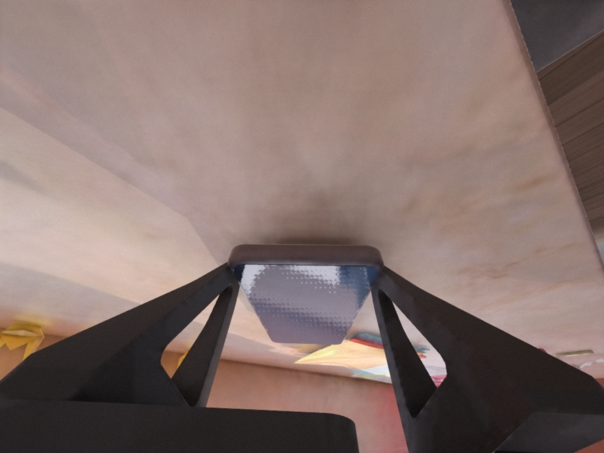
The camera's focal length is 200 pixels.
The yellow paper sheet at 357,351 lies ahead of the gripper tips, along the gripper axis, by 6.4cm.
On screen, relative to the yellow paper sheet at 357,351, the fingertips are higher.
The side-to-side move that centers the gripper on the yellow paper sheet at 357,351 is 7.0cm right.
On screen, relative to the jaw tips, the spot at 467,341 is lower.
